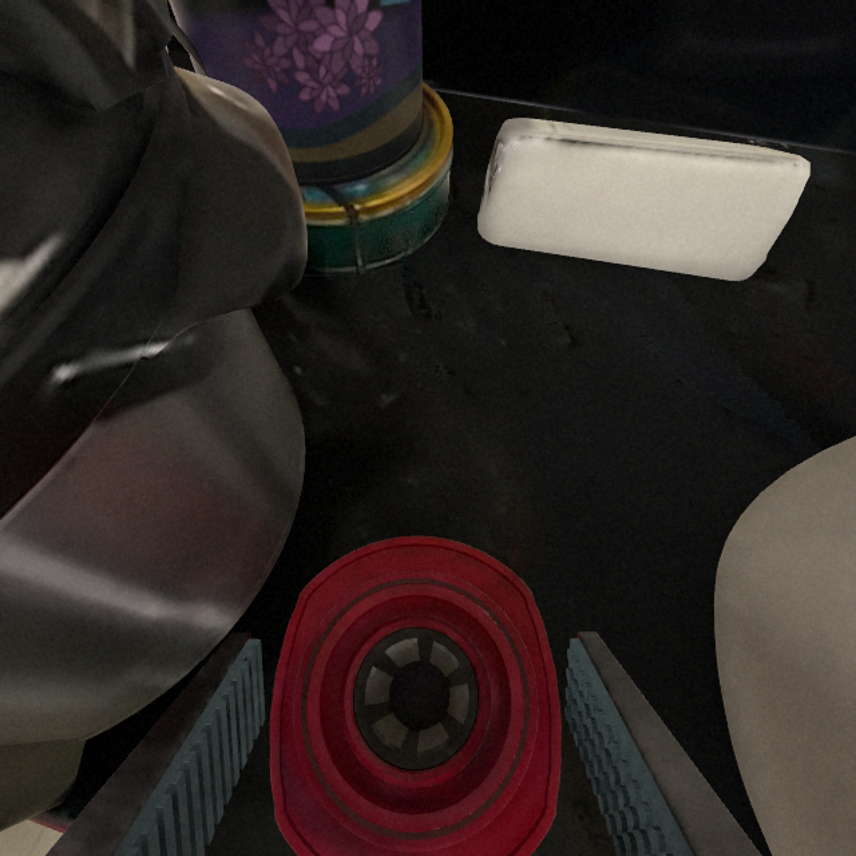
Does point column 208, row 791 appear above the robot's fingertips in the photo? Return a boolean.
false
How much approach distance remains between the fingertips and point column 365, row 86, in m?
roughly 0.189 metres
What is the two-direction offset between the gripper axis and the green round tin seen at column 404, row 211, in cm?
1.2 centimetres to the left and 17.3 centimetres up
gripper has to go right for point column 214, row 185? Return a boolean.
false
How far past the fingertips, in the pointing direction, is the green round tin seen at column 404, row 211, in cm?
roughly 22.6 centimetres
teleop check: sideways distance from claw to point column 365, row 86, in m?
0.032 metres to the left
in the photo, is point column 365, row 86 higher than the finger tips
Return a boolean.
true
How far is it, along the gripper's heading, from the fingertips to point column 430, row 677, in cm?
roughly 8.8 centimetres
